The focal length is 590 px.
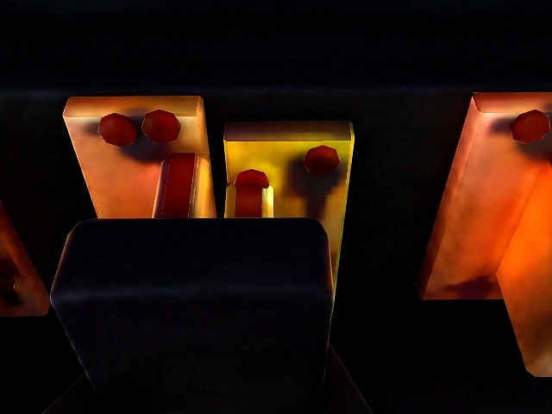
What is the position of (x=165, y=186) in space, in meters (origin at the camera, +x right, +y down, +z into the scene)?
(-0.019, -0.003, 0.100)

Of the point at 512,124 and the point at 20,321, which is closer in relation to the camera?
the point at 512,124

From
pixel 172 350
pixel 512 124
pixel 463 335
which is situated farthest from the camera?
pixel 463 335

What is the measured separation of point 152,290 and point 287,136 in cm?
4.3

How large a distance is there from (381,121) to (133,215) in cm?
5.1

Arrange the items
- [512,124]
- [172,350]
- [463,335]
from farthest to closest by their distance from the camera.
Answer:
[463,335] > [512,124] > [172,350]

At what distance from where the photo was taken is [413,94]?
10.1 centimetres

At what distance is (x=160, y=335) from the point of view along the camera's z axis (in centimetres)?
7.6

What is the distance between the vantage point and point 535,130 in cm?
9.9

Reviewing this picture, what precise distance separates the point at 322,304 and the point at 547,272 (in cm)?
5.6

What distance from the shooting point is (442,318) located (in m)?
0.186

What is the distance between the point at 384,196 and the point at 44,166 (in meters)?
0.066

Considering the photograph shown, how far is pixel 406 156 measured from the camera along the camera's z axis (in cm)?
11.1

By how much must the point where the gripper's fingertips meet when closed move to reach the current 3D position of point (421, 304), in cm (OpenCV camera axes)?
(5.4, -0.1, 6.4)

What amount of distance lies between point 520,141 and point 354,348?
97 millimetres

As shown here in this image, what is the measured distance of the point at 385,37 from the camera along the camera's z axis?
11.1 cm

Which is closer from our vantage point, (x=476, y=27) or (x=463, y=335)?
(x=476, y=27)

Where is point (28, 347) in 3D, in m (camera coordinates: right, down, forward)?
(-0.075, 0.043, 0.180)

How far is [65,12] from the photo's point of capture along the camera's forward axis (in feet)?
0.364

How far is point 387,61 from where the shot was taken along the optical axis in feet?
0.345

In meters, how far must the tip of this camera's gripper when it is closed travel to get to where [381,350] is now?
0.077

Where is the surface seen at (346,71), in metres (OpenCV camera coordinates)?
(0.012, -0.024, 0.103)

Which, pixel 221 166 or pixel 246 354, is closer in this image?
pixel 246 354

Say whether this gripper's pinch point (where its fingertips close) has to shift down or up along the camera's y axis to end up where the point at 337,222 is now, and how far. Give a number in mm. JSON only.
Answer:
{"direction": "up", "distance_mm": 28}

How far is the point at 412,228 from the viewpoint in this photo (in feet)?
0.416

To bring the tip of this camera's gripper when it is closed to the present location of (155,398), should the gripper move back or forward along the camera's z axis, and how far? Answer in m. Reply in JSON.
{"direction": "back", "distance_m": 0.027}

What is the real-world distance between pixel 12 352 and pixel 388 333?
11.5cm
